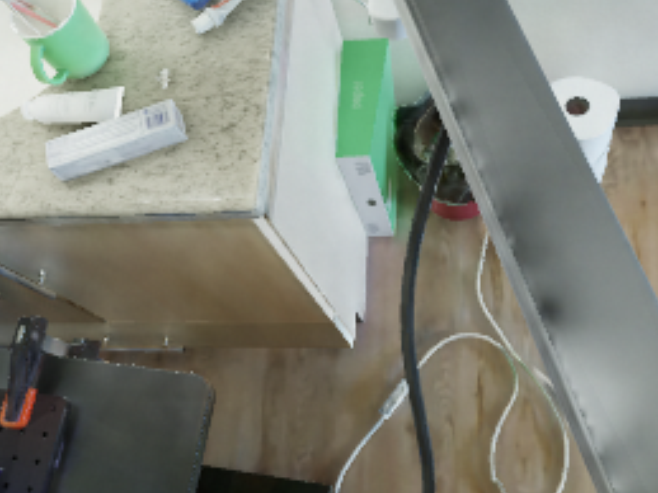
> Please tell me the depth of the cabinet drawer at <158, 339> as seen from the camera. Measure in feet. A rough figure will do.
5 feet
> Tell me the distance from the viewpoint to the green box at <372, 120>. Measure in feet. A rough figure will do.
4 feet
> Estimate the camera's range to point <250, 468>. Measure in feet. A rough figure will do.
5 feet
> Find the depth of point <374, 186>. Measure in feet. A rough figure will do.
4 feet
> Estimate how far the green mug at <69, 44> lies from the green box at <372, 120> in the physical scene. Measure in feet. A rough figure will do.
2 feet
> Is the white tube at <57, 108> less than 4 feet away from where the picture was taken?
yes
